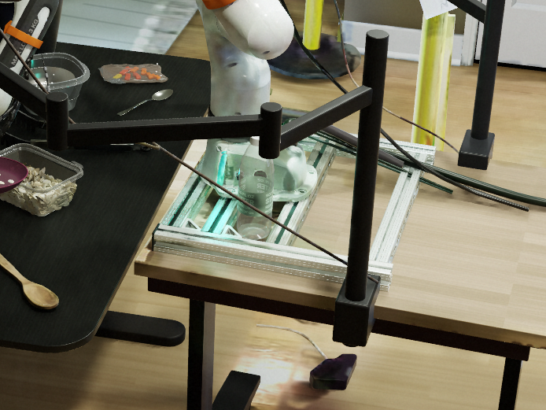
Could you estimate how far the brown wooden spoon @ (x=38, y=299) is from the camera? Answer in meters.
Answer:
~2.81 meters
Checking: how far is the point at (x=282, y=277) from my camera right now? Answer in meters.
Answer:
~2.83 meters
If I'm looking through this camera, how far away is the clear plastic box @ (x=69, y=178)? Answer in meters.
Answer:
~3.07 meters
